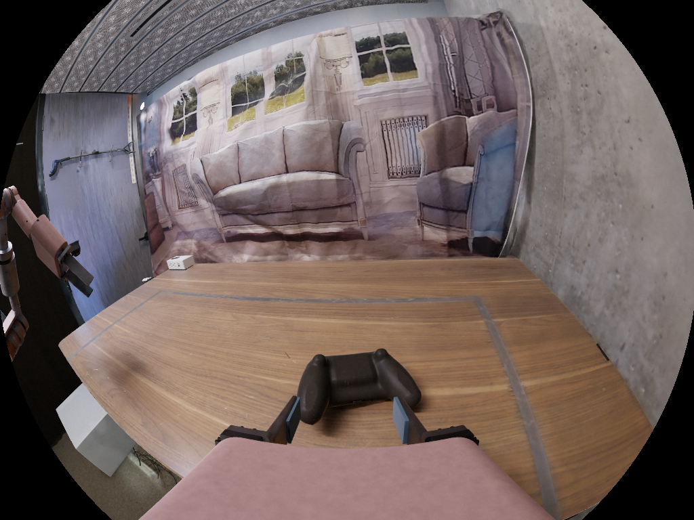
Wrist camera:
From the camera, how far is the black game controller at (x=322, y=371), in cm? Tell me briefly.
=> The range from the camera to the black game controller at (x=322, y=371) is 29.1 cm.
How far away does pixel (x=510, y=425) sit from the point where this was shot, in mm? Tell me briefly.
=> Pixel (x=510, y=425) is at a depth of 207 mm.
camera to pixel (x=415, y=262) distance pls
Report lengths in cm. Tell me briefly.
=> From the lens, pixel (x=415, y=262) is about 74.2 cm away.
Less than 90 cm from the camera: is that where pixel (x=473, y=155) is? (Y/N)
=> Y.
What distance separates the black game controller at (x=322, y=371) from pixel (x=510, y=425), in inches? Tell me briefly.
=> Taking depth into account, the black game controller at (x=322, y=371) and pixel (x=510, y=425) are 10.4 in apart.
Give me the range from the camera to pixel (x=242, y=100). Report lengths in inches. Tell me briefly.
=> Pixel (x=242, y=100) lies at roughly 27.5 in from the camera.
